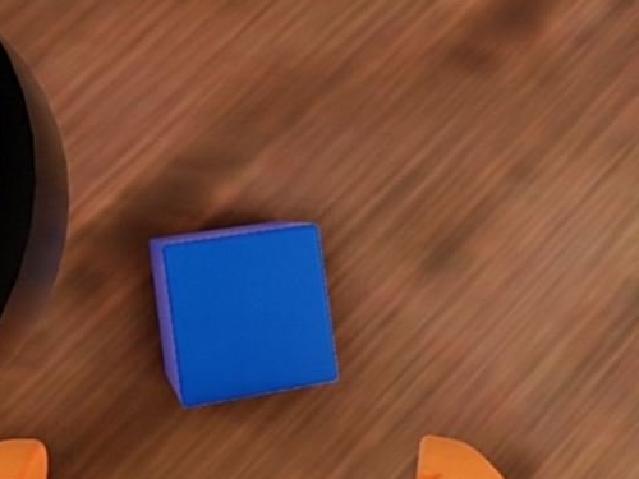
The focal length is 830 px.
1. Depth estimate for the blue cube @ (216, 346), please. Round it. Don't use digits.
Ten centimetres
2. The point at (371, 61) - right of the hand or not?
Yes
3. Based on the hand-eye camera, up or down to aim at the point at (371, 61)?
Up
